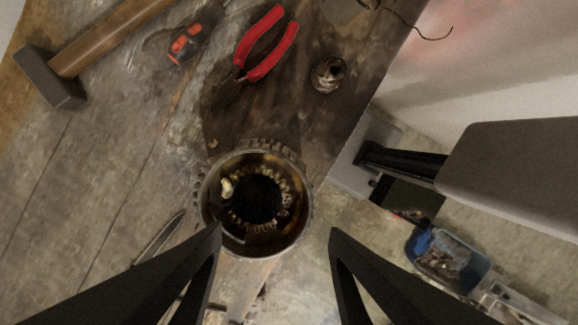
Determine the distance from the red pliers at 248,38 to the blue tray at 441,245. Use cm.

Somewhere around 179.4 cm.

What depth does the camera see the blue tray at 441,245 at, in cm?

The depth is 154.7 cm.

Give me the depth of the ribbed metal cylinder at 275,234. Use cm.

I'd estimate 27.6 cm.

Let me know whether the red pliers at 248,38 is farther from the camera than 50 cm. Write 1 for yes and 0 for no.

0

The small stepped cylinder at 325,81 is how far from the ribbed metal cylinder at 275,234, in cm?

22.3 cm or so.

